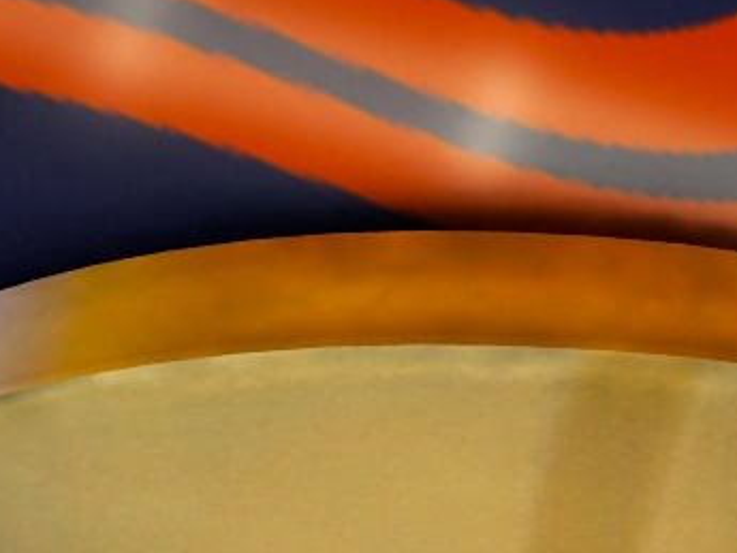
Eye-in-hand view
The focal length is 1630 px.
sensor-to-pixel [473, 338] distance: 0.071 m
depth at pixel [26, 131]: 0.080 m
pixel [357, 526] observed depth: 0.079 m
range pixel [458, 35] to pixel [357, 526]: 0.024 m
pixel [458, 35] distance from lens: 0.075 m
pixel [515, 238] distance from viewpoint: 0.076 m
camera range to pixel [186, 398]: 0.074 m
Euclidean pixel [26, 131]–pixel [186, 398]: 0.017 m
